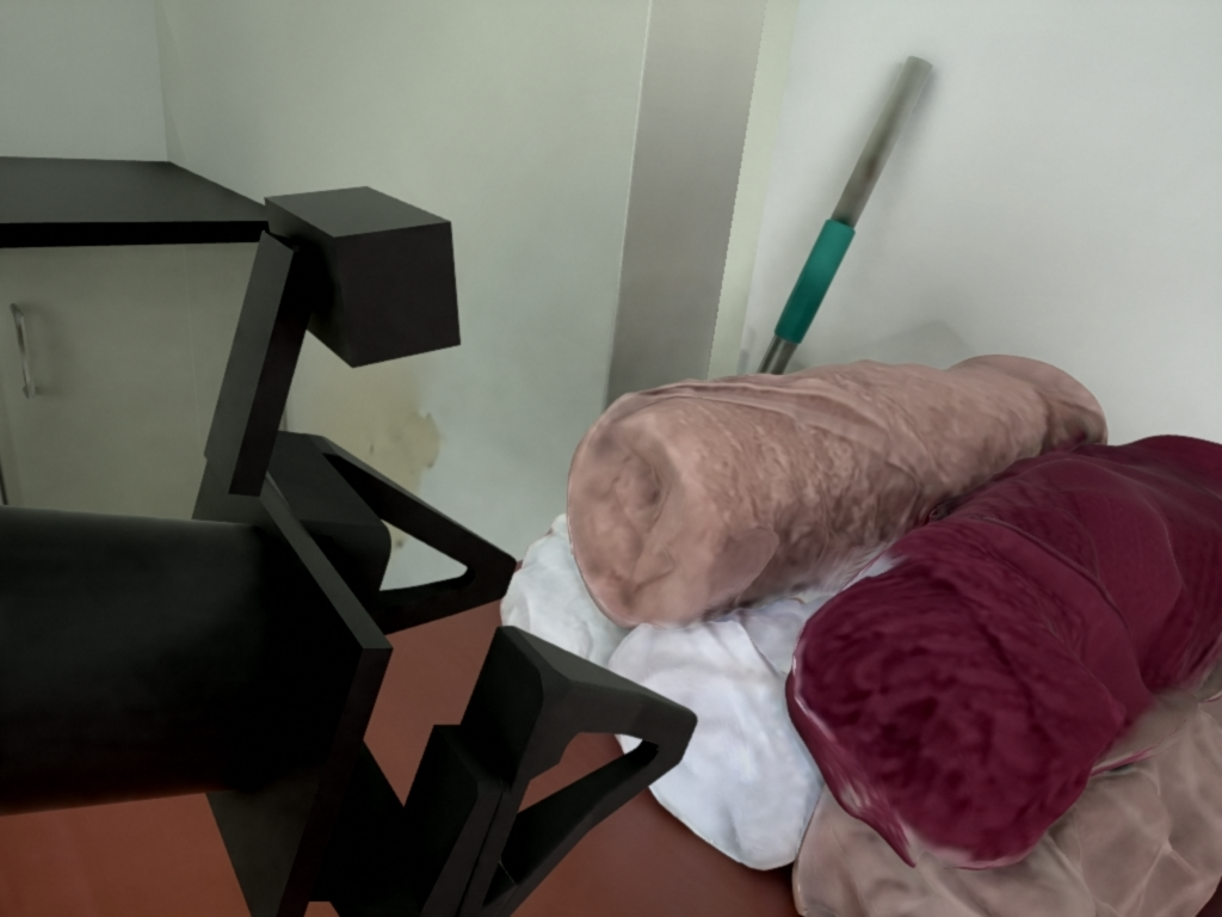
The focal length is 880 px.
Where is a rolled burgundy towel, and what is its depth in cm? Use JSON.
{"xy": [1035, 646], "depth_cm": 28.8}
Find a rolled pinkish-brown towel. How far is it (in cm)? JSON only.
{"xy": [820, 455], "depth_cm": 41.6}
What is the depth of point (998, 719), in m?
0.28
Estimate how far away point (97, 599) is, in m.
0.15
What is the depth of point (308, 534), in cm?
18.8
